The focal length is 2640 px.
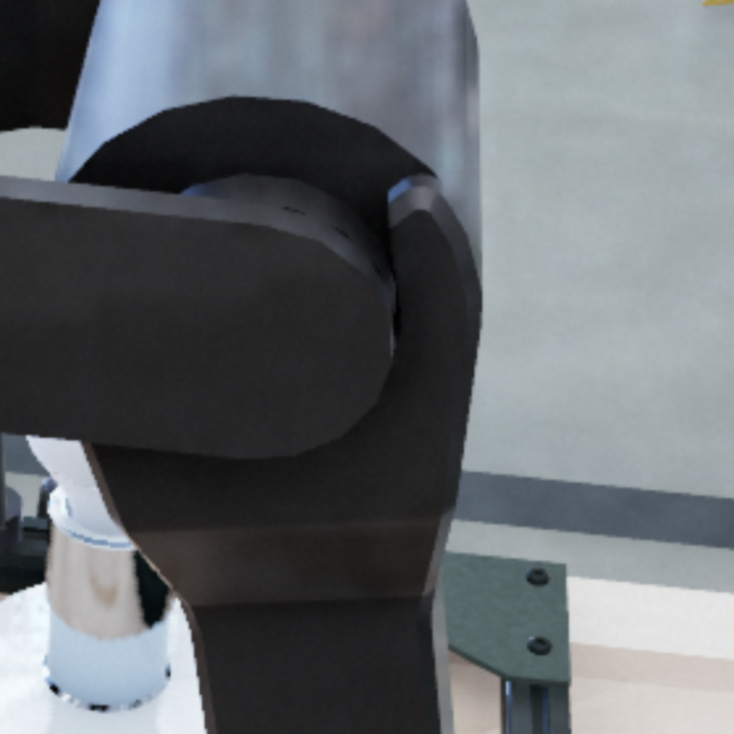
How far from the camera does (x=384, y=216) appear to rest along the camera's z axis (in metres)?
0.33

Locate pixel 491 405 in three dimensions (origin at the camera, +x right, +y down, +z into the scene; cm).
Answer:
(10.9, 3.3, 231.0)

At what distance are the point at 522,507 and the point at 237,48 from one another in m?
1.87

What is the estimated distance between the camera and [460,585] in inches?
34.42

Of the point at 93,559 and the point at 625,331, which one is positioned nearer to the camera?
the point at 93,559

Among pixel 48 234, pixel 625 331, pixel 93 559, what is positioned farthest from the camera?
pixel 625 331

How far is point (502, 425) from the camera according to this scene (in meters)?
2.29

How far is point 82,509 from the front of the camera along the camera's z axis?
0.77 m

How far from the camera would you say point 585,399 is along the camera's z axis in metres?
2.33

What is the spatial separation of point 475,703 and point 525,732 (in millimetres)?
41

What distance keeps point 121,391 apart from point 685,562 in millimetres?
1855

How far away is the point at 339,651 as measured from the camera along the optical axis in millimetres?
381

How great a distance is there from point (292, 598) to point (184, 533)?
0.03 m

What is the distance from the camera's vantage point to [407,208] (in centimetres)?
32.2

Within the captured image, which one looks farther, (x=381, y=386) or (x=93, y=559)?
(x=93, y=559)

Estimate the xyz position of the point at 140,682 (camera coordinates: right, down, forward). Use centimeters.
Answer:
(-6.9, 9.6, 80.7)

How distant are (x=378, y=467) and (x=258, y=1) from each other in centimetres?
6.3

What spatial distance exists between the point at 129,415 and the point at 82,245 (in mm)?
26

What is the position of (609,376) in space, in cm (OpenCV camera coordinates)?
(21.7, 0.8, 236.5)

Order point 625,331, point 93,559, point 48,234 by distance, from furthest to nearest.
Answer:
point 625,331, point 93,559, point 48,234

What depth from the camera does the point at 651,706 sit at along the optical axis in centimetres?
87.0

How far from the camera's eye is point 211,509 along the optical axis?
349 millimetres
